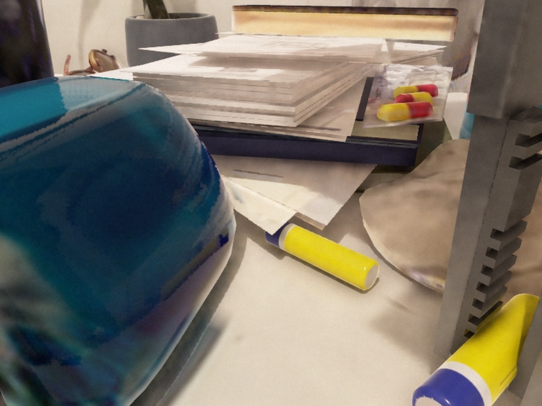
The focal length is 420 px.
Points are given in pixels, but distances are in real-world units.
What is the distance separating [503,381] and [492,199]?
3.4 centimetres

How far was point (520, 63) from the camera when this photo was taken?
6.6cm

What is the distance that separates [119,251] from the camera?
0.09 metres

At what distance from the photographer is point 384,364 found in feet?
0.36

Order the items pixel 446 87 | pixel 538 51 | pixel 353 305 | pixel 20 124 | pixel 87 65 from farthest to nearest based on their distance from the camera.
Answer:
pixel 87 65
pixel 446 87
pixel 353 305
pixel 20 124
pixel 538 51

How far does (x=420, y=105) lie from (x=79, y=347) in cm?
14.3

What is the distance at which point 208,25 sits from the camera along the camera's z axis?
1.118ft

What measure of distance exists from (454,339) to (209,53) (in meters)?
0.14

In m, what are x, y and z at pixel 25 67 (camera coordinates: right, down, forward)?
(-0.133, -0.073, 0.227)

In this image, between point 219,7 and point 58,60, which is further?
point 58,60

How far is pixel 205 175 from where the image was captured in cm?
13.2

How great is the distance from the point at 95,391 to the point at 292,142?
134 millimetres

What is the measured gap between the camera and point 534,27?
0.07m

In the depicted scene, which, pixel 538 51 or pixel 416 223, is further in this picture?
pixel 416 223

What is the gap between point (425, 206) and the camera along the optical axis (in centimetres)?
14.0

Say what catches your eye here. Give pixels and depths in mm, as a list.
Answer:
- receipt (308,42): 196 mm
- pill packet (415,96): 175 mm
- board eraser (250,17): 274 mm
- dark blue book (346,153): 188 mm
- yellow battery (305,247): 143 mm

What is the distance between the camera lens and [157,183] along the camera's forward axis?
0.11m

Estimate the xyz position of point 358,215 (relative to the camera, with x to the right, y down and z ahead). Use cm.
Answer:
(3.8, 0.5, 18.0)
